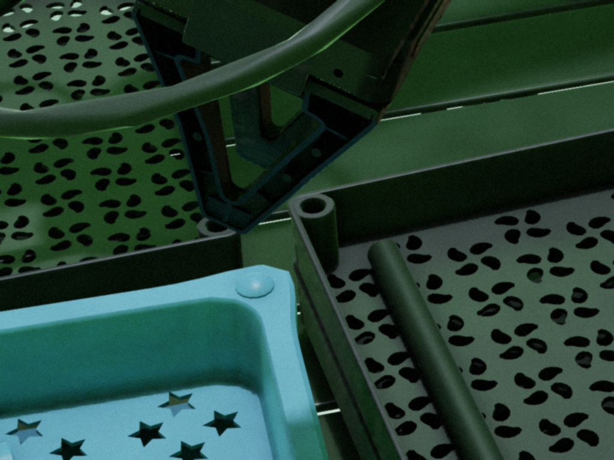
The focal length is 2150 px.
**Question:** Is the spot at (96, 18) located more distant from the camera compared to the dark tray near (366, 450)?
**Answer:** Yes

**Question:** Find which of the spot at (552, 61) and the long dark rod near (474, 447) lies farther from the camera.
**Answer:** The spot at (552, 61)

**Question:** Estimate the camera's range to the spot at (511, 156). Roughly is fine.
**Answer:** 79 cm

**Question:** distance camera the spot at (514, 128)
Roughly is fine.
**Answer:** 91 cm

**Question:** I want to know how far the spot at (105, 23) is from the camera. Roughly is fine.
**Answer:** 100 cm

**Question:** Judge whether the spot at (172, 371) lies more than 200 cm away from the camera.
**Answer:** No

